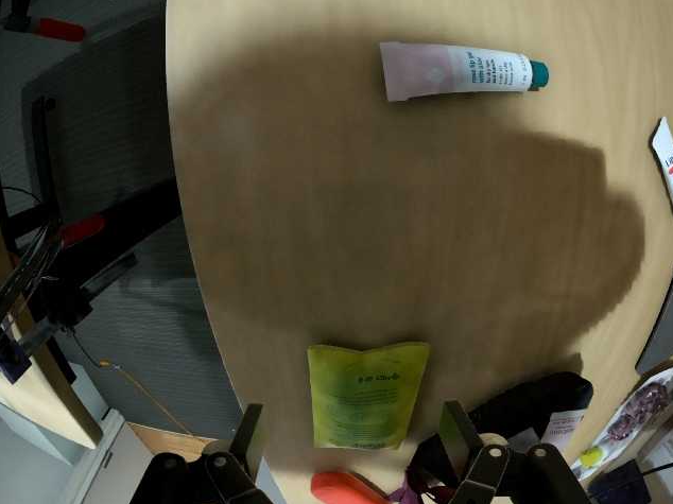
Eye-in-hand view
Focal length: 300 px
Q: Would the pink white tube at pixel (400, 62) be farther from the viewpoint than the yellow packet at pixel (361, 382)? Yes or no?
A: no
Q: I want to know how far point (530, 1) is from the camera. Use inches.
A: 3.3 inches
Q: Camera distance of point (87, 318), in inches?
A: 43.2 inches
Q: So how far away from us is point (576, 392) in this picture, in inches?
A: 5.2 inches
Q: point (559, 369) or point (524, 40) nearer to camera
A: point (524, 40)
